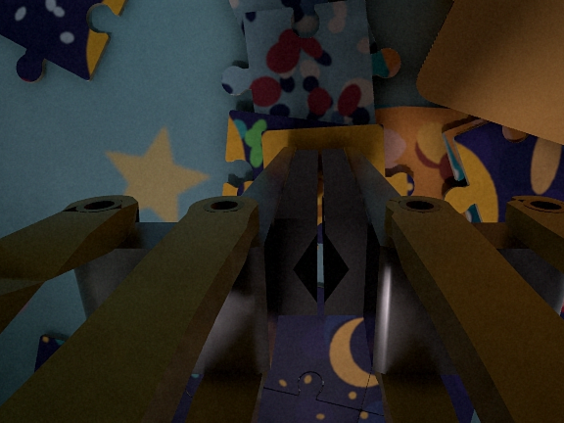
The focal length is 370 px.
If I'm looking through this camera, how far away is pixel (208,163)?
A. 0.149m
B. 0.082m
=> A
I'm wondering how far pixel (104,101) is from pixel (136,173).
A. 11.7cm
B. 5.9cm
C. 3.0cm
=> C
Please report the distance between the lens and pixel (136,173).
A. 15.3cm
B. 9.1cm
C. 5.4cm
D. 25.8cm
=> A
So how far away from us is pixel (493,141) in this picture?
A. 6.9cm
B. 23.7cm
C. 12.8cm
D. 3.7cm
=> C
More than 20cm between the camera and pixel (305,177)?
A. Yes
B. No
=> B
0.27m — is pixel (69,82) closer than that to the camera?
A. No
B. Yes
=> B
